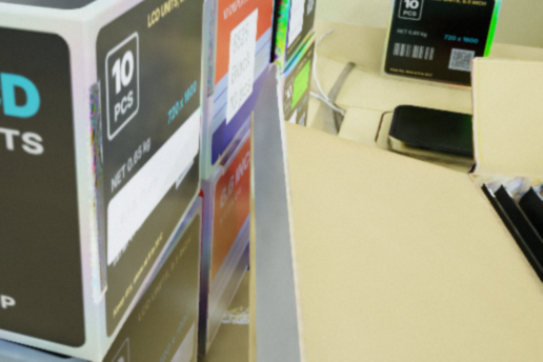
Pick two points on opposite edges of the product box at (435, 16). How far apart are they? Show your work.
Physical size ≈ 9.5 cm
Opposite edges: (389, 10), (496, 26)
Apparent size = √((496 - 389)² + (26 - 10)²) = 108 px
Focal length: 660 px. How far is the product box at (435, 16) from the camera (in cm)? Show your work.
Distance from the camera = focal length × physical size / apparent size = 660 × 9.5 / 108 = 58.1 cm
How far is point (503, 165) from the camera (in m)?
0.27
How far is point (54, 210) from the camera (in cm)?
15.9
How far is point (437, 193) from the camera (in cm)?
24.5
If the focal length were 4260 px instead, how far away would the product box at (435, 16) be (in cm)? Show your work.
Distance from the camera = focal length × physical size / apparent size = 4260 × 9.5 / 108 = 374.7 cm
